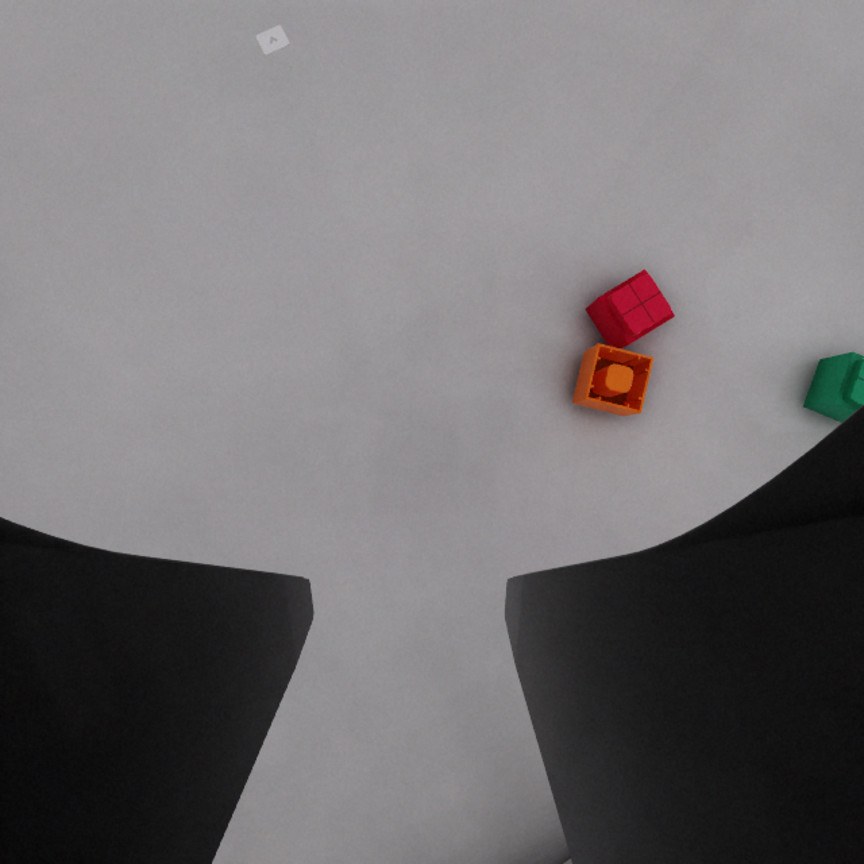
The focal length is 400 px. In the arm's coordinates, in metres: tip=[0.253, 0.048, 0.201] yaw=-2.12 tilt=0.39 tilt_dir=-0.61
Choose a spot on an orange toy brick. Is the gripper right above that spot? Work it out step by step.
Orange toy brick: at (621, 377)
Spot straight below the gripper: (416, 510)
Error right in the image ≈ 0.112 m
Error up in the image ≈ 0.076 m
Image right, in the arm's axes = (cos(yaw), sin(yaw)) = (cos(-2.12), sin(-2.12)) = (-0.522, -0.853)
Image up, in the arm's axes = (-sin(yaw), cos(yaw)) = (0.853, -0.522)
Move = error right · image right + error up · image up = 0.112 · (-0.522, -0.853) + 0.076 · (0.853, -0.522) = (0.006, -0.135) m
New position = tip + move = (0.253, 0.048) + (0.006, -0.135) = (0.259, -0.087) m
Distance to move = √(0.006² + (-0.135)²) = 0.135 m
Lined up (within 0.02 m)? 0.135 ≥ 0.02, so no
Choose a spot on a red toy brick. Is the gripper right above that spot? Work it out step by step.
Red toy brick: at (627, 305)
Spot straight below the gripper: (416, 510)
Error right in the image ≈ 0.116 m
Error up in the image ≈ 0.115 m
Image right, in the arm's axes = (cos(yaw), sin(yaw)) = (cos(-2.12), sin(-2.12)) = (-0.522, -0.853)
Image up, in the arm's axes = (-sin(yaw), cos(yaw)) = (0.853, -0.522)
Move = error right · image right + error up · image up = 0.116 · (-0.522, -0.853) + 0.115 · (0.853, -0.522) = (0.038, -0.159) m
New position = tip + move = (0.253, 0.048) + (0.038, -0.159) = (0.291, -0.111) m
Distance to move = √(0.038² + (-0.159)²) = 0.163 m
Lined up (within 0.02 m)? 0.163 ≥ 0.02, so no
